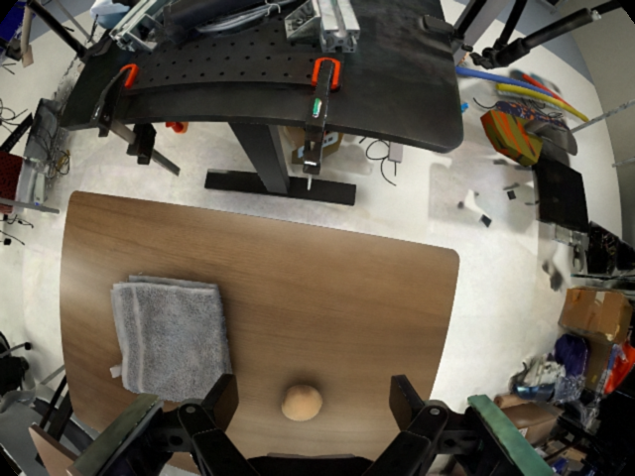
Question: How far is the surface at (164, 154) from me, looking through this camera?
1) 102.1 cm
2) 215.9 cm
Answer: 1)

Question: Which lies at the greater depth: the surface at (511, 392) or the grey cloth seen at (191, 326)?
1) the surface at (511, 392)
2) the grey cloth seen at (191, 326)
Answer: 1)

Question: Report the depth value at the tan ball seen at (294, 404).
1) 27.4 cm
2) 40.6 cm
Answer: 1)

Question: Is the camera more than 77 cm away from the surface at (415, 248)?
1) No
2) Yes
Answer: 1)

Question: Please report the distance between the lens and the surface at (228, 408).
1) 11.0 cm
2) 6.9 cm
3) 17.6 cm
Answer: 1)

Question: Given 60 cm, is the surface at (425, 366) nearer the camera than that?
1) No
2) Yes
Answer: 2)

